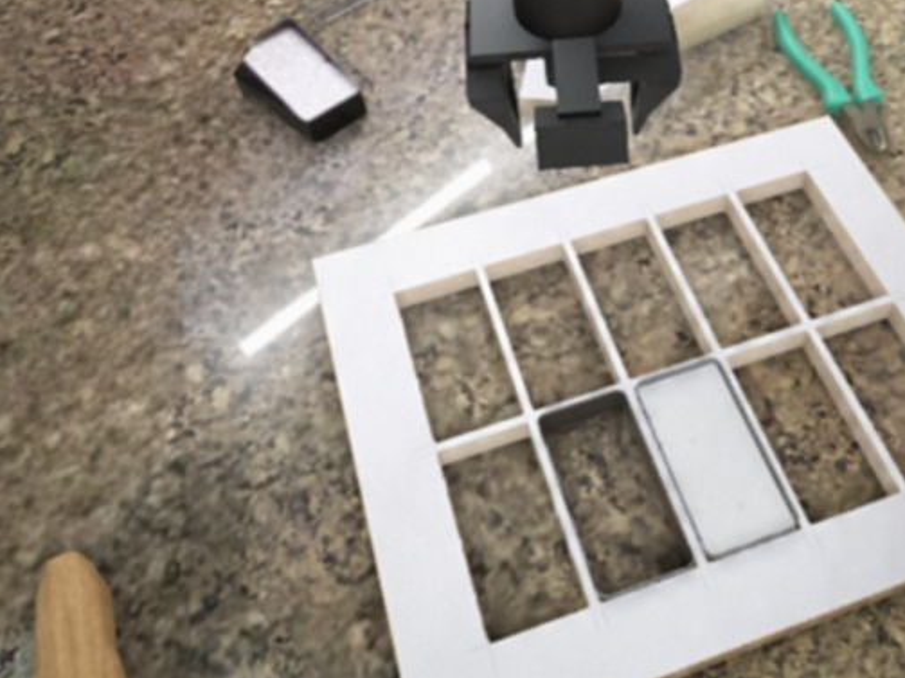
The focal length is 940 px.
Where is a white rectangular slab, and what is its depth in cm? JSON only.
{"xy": [734, 495], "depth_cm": 49.3}
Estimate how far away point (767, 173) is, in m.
0.627
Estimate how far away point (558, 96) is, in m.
0.433
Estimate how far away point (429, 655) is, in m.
0.450
